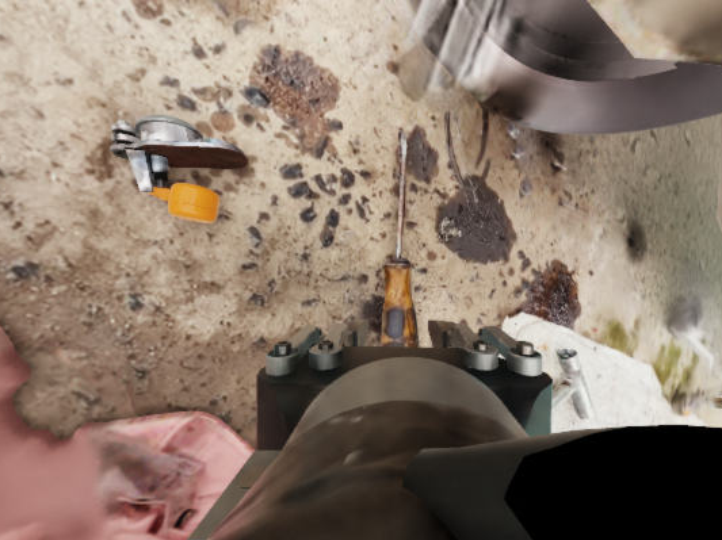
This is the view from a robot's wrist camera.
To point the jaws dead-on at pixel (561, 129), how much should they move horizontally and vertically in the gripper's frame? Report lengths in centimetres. Right by 18.2 centimetres, up by 19.7 centimetres
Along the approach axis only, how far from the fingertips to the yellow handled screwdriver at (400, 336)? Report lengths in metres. 0.027 metres
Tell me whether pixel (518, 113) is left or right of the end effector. Right
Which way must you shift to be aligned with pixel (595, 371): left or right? Right
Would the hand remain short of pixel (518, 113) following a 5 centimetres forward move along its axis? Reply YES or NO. YES
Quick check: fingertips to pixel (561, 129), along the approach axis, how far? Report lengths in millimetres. 89 millimetres
